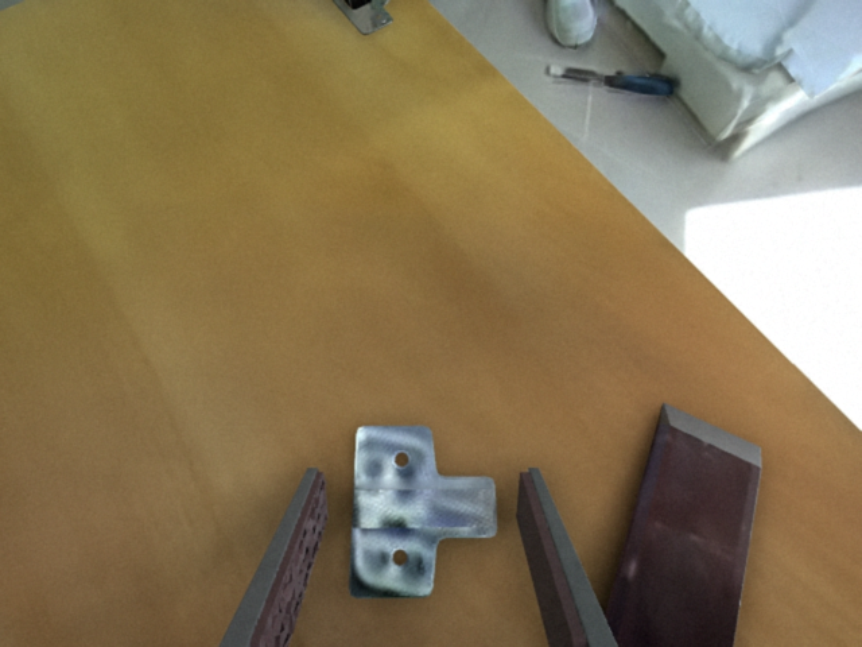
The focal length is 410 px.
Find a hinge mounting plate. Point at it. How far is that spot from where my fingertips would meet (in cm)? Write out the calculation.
Where the fingertips would meet: at (423, 494), depth ≈ 13.9 cm
Hinge mounting plate: at (407, 503), depth ≈ 14.3 cm
Ahead = object depth − fingertip depth = 14.3 − 13.9 = 0.4 cm
Right of the fingertips ≈ -0.6 cm
Down from the fingertips ≈ 0.4 cm
Distance = √(ahead² + right² + down²) = √(0.4² + (-0.6)² + 0.4²) = 0.8 cm
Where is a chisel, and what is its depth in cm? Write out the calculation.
Position in the image: (626, 84)
Opposite edges: (552, 73), (673, 88)
Size in pixels = √((673 − 552)² + (88 − 73)²) = 122 px
True size ≈ 23.1 cm
Distance from the camera = focal length × true size ÷ size in pixels = 410 × 23.1 ÷ 122 = 77.6 cm
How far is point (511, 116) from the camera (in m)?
0.202
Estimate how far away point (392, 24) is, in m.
0.219
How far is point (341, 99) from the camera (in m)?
0.203
